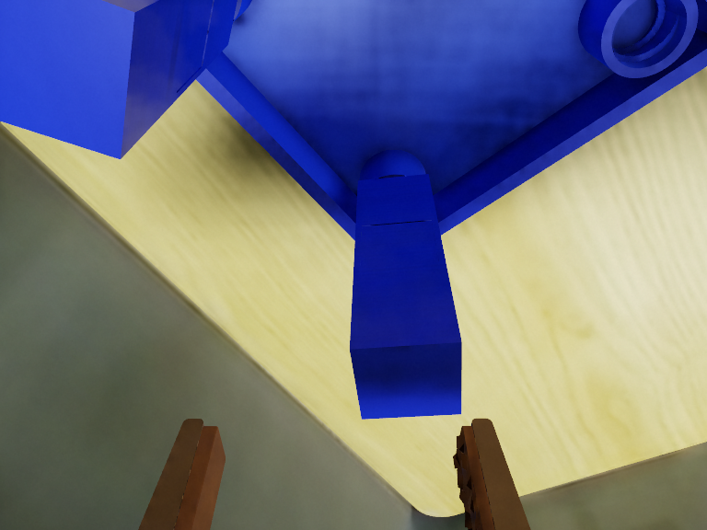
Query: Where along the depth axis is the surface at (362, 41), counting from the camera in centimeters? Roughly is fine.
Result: It's 21 centimetres away.
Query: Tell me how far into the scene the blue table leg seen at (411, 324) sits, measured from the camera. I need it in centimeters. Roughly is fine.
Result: The blue table leg seen at (411, 324) sits about 14 centimetres away.
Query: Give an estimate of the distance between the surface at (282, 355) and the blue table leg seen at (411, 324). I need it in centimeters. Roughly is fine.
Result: Close to 20 centimetres.
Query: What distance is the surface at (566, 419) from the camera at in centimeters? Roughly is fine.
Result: Somewhere near 35 centimetres.
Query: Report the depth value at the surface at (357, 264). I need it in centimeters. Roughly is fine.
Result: It's 17 centimetres away.
